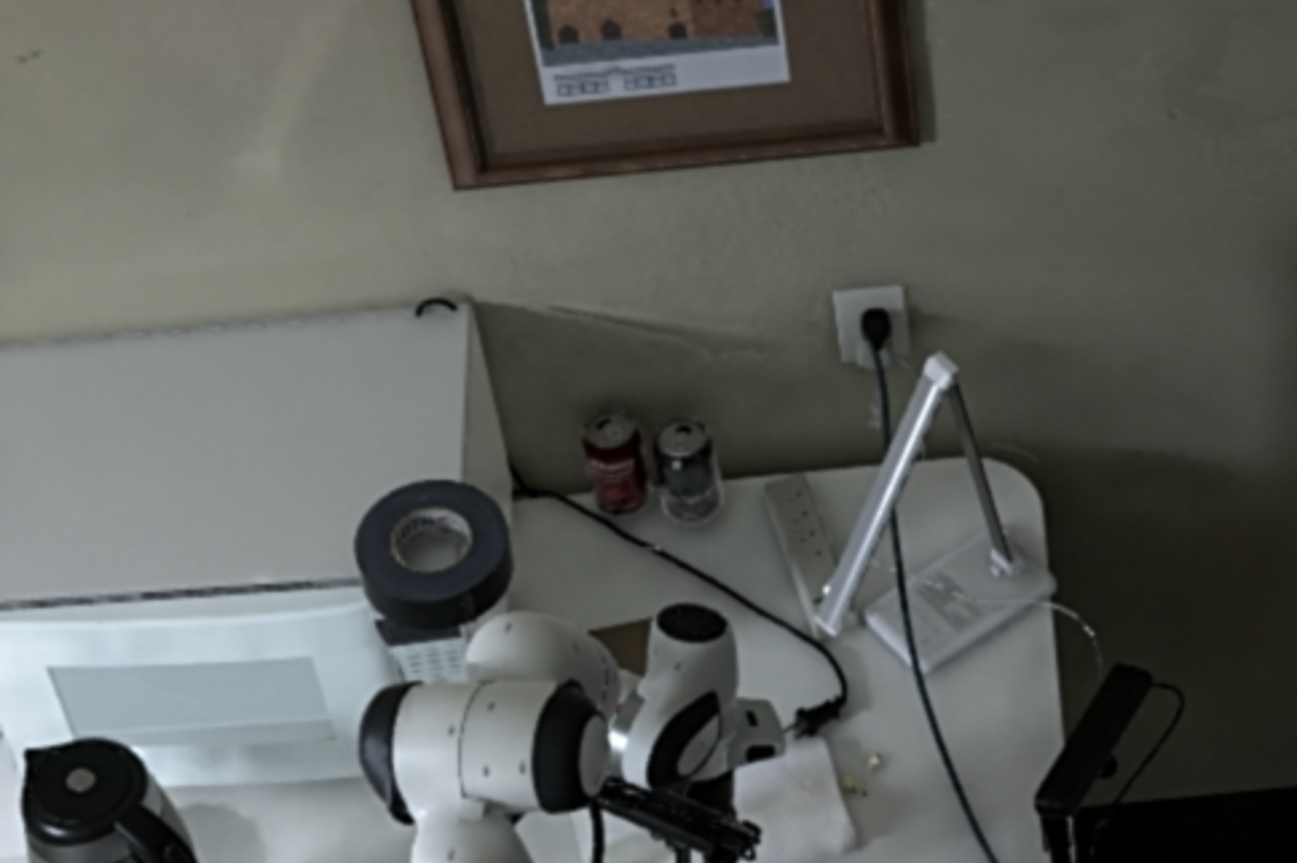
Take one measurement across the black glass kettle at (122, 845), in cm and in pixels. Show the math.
True span ≈ 16.2 cm
Edge pixels: (29, 862), (189, 833)
Span in the image = √((189 - 29)² + (862 - 833)²) = 163 px
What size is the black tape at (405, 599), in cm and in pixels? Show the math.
True span ≈ 15.1 cm
Edge pixels: (359, 573), (508, 536)
Span in the image = √((508 - 359)² + (573 - 536)²) = 154 px
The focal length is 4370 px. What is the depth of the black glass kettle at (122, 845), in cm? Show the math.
Distance = focal length × true span / span in the image = 4370 × 16.2 / 163 = 434.3 cm
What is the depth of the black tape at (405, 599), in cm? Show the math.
Distance = focal length × true span / span in the image = 4370 × 15.1 / 154 = 428.5 cm
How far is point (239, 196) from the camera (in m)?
4.436
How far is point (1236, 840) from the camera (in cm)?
537.5
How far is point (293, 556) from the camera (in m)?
4.384
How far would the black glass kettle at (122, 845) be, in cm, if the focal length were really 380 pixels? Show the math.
Distance = focal length × true span / span in the image = 380 × 16.2 / 163 = 37.8 cm
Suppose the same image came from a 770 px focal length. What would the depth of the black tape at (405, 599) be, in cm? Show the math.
Distance = focal length × true span / span in the image = 770 × 15.1 / 154 = 75.5 cm
